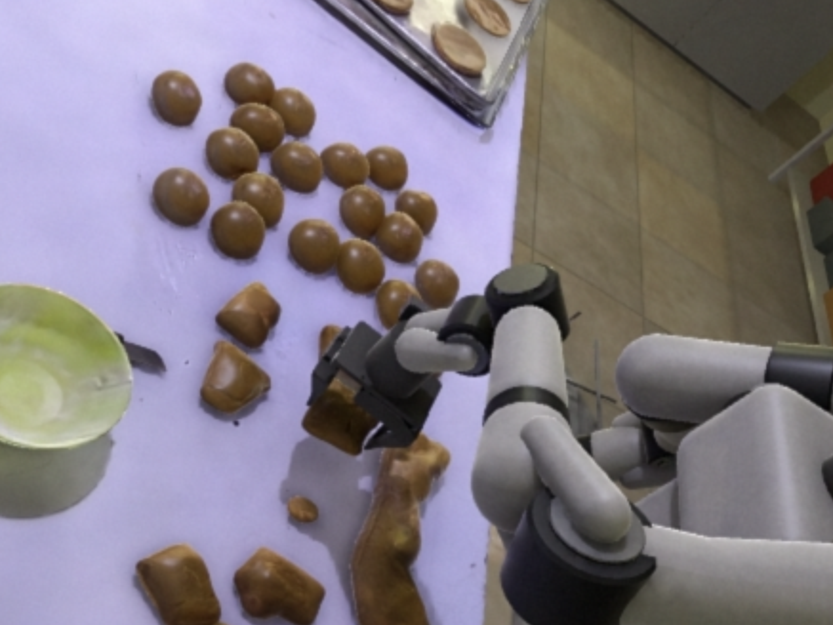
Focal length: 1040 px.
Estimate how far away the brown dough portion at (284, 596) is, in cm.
94.9
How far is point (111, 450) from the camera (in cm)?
92.8
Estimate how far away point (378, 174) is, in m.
1.330
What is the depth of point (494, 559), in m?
2.457
